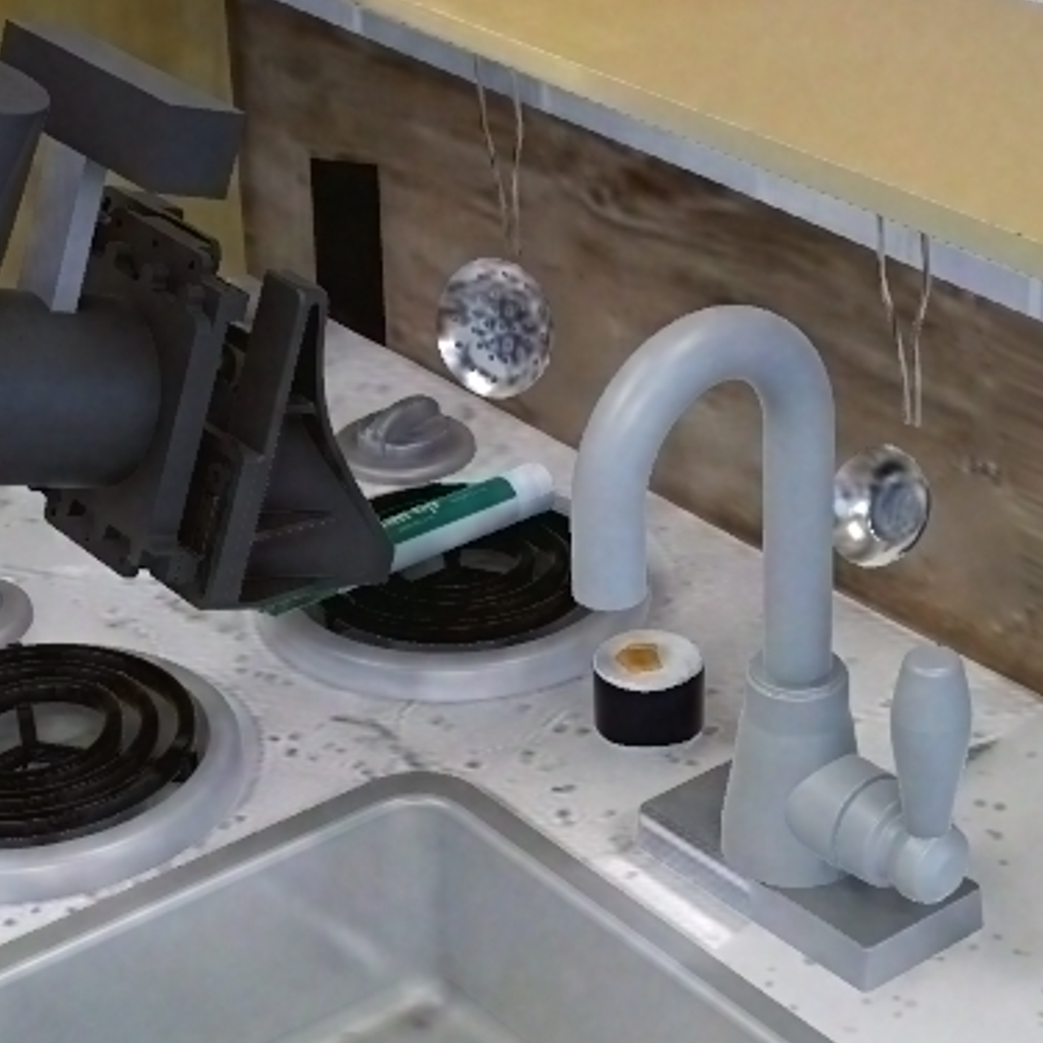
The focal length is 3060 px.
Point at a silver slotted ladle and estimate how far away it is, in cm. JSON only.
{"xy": [517, 281], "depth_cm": 107.5}
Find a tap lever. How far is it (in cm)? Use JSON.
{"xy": [927, 739], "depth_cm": 80.8}
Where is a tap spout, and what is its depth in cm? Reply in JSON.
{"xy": [603, 478], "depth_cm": 76.8}
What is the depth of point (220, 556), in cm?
88.6
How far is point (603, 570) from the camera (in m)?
0.778
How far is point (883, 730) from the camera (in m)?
0.964
